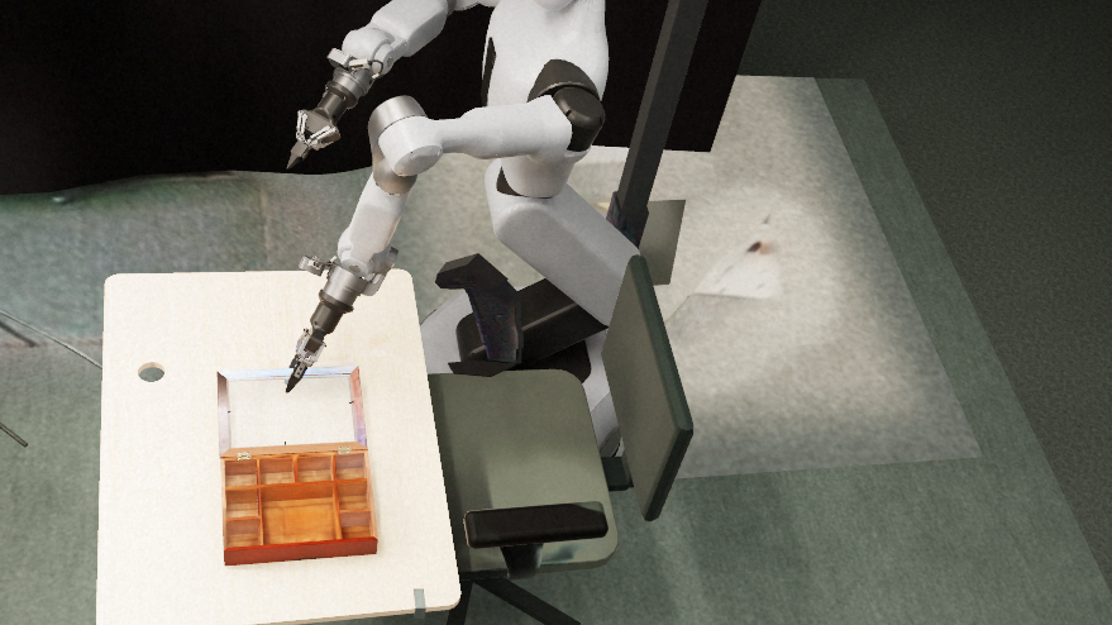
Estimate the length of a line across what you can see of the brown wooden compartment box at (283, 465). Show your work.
Actual size ~ 25.9 cm
Opposite edges: (220, 468), (369, 461)
Size in pixels = sqrt((369 - 220)**2 + (468 - 461)**2) = 149 px
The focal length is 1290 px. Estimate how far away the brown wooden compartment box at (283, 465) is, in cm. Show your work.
Distance from the camera = focal length * actual size / size in pixels = 1290 * 25.9 / 149 = 224.2 cm
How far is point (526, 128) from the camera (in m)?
2.214
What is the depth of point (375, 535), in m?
2.264
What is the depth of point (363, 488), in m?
2.349
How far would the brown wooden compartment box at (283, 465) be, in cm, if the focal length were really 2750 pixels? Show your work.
Distance from the camera = focal length * actual size / size in pixels = 2750 * 25.9 / 149 = 478.0 cm
